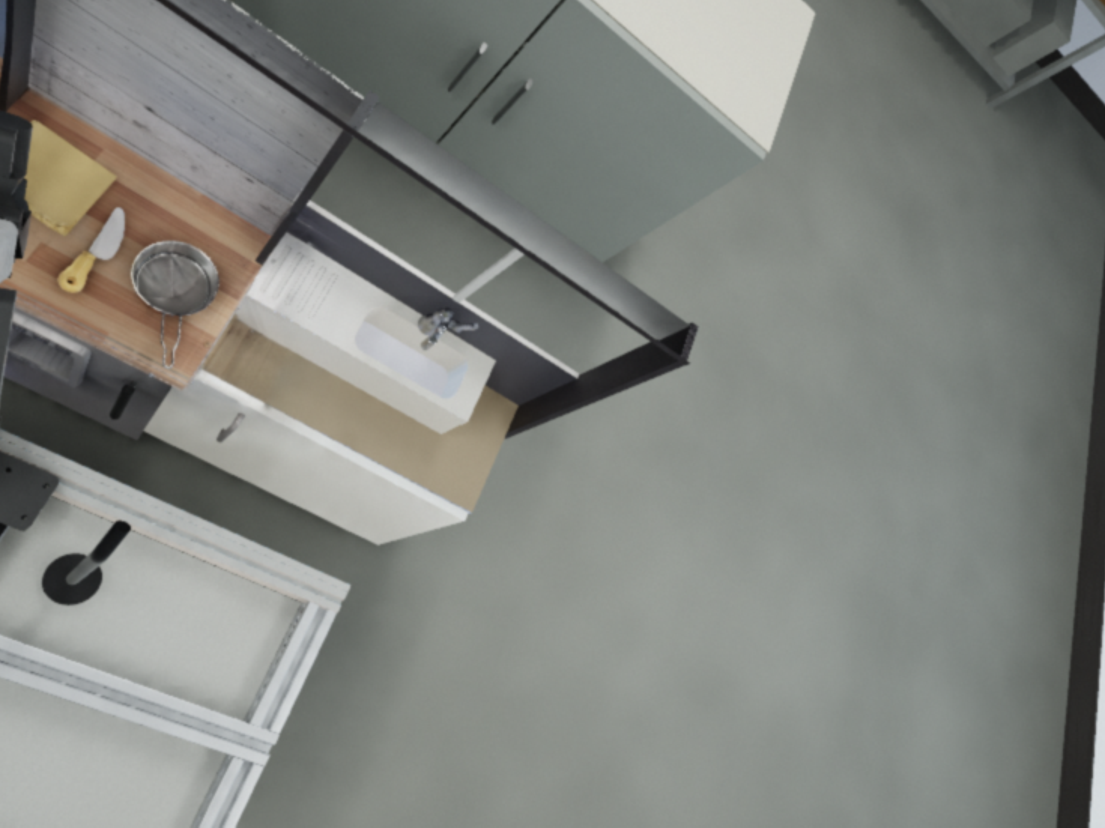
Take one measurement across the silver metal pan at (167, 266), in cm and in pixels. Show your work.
Real size: about 8.6 cm
Edges: (152, 309), (219, 284)
Size in the image = sqrt((219 - 152)^2 + (309 - 284)^2) = 72 px
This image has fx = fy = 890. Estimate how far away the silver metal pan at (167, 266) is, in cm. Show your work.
Depth = focal length * real size / size in the image = 890 * 8.6 / 72 = 106.3 cm
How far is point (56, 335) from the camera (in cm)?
117.0
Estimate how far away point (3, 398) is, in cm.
145.7
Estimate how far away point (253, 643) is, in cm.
115.8
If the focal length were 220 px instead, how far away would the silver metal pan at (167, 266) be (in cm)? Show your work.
Depth = focal length * real size / size in the image = 220 * 8.6 / 72 = 26.3 cm
